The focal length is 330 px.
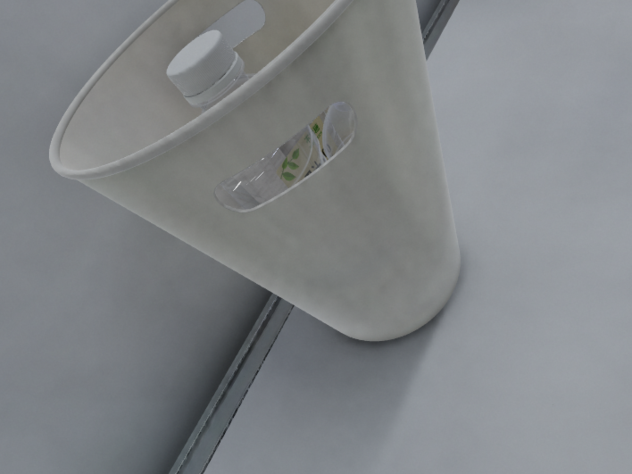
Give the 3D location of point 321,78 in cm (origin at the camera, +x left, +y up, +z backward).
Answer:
(-0.3, 5.1, -11.5)

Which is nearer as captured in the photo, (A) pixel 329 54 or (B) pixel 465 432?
(A) pixel 329 54

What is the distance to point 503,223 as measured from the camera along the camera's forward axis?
300 mm

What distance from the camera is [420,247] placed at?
0.207 meters

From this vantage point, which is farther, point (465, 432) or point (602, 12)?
point (602, 12)

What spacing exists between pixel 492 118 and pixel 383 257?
0.294 m

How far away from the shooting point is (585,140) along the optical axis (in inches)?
11.99

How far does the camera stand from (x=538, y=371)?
21.9cm

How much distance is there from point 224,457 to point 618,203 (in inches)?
16.69

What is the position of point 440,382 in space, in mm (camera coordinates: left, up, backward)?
(-104, -120, -250)

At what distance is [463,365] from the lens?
0.248 metres

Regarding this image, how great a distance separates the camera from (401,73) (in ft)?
0.458

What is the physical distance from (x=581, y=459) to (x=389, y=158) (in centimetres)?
22.6

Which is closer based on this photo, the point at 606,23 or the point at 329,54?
the point at 329,54

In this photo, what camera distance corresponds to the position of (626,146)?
0.280m

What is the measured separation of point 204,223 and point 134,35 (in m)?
0.165

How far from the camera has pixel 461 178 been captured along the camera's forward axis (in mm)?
355
